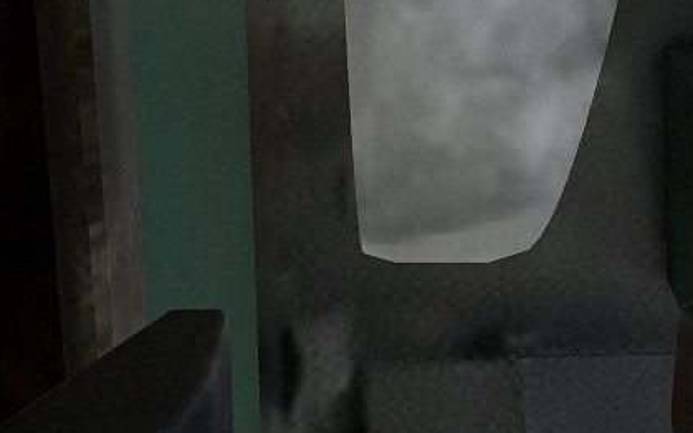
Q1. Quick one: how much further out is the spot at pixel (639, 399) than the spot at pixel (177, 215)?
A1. 0.269m

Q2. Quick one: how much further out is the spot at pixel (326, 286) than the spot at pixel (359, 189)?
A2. 0.782m

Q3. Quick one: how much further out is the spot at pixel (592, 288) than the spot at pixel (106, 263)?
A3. 0.597m

